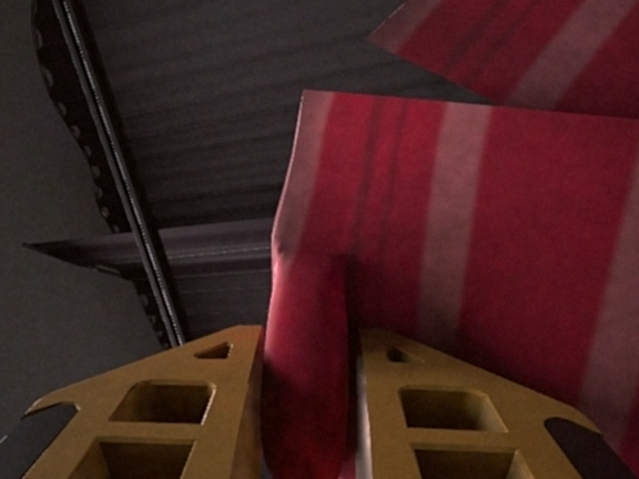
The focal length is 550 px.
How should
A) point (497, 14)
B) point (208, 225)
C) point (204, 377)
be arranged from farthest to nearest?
point (208, 225) > point (497, 14) > point (204, 377)

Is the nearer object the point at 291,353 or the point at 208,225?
the point at 291,353

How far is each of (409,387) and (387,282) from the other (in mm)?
22

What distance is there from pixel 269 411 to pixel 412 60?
2.35 inches

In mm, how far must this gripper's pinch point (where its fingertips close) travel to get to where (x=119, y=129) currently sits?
1172

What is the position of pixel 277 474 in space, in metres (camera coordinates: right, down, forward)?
(-0.006, 0.035, 0.082)

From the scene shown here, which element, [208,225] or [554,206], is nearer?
[554,206]

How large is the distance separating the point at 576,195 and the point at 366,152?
3.0 cm

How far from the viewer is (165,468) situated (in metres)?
0.061

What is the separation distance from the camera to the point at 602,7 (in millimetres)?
90

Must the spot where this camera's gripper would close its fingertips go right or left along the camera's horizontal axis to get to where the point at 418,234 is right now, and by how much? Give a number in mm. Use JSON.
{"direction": "right", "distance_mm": 17}

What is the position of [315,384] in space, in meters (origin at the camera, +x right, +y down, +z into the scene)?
(-0.001, 0.020, 0.076)

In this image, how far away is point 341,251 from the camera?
8.7 cm

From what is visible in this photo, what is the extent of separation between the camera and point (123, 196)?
46.76 inches

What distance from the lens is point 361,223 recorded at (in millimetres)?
87

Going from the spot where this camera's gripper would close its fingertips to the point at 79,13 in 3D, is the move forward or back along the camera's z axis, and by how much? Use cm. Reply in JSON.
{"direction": "forward", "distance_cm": 97.7}

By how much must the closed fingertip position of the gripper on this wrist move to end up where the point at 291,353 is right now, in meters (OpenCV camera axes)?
(-0.002, -0.002, -0.018)

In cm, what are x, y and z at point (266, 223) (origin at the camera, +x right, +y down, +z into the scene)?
(-18.1, -5.5, 187.7)

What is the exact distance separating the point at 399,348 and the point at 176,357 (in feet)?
0.107

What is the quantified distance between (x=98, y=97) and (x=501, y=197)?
1.167 meters

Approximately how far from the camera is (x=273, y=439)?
7.9 cm

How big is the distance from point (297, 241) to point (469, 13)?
0.047 metres

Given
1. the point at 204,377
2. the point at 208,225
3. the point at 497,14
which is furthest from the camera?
the point at 208,225

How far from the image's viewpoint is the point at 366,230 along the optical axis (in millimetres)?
87

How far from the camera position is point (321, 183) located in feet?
0.295

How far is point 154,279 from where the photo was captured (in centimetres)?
125.9
